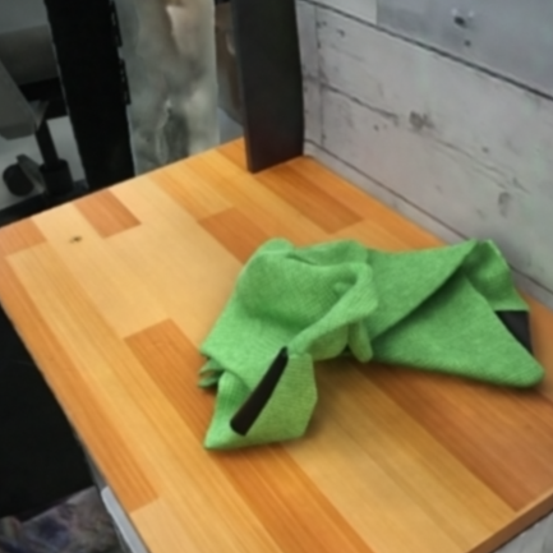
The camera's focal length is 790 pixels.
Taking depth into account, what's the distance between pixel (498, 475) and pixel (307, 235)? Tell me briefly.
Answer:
Approximately 22.4 centimetres.
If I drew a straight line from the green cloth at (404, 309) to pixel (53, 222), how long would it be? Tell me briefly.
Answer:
That's roughly 27.9 centimetres.
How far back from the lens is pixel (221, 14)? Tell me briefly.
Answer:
It's 196.4 centimetres away.
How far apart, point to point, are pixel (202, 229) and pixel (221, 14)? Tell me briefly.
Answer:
Somewhere around 154.6 centimetres.
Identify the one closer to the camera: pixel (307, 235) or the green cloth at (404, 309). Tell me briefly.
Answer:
It looks like the green cloth at (404, 309) is nearer.
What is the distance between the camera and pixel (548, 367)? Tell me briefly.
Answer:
Around 39.7 centimetres.
